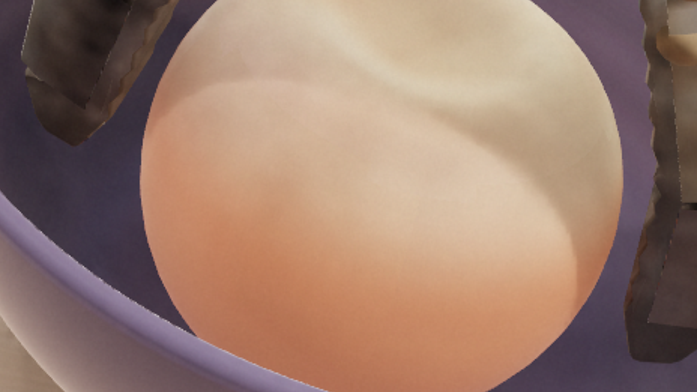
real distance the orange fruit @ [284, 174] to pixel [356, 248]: 14mm.
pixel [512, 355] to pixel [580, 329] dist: 45mm.
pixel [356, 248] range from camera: 289mm.
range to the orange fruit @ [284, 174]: 290mm.
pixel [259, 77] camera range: 295mm.
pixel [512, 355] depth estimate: 308mm.
